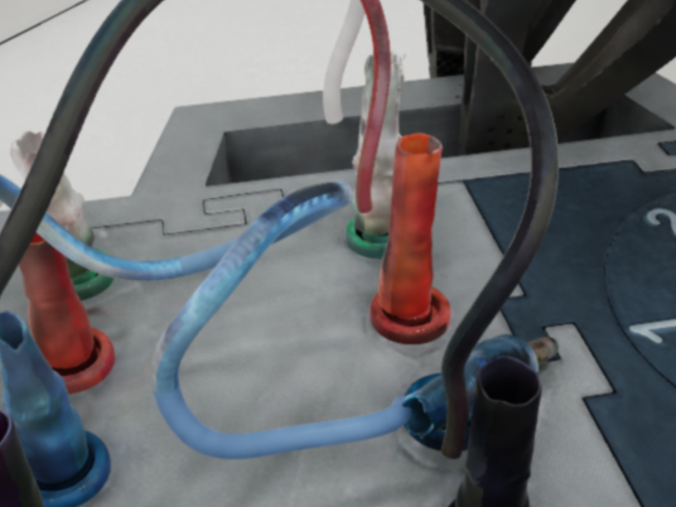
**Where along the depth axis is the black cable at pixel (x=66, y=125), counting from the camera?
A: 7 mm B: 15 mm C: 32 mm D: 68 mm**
D

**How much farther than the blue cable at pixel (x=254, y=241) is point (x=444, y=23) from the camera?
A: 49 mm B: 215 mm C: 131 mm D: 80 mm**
C

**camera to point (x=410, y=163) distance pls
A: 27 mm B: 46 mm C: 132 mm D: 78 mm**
C

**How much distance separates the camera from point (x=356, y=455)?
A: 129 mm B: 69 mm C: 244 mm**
A

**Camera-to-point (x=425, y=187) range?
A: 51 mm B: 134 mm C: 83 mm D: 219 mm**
B

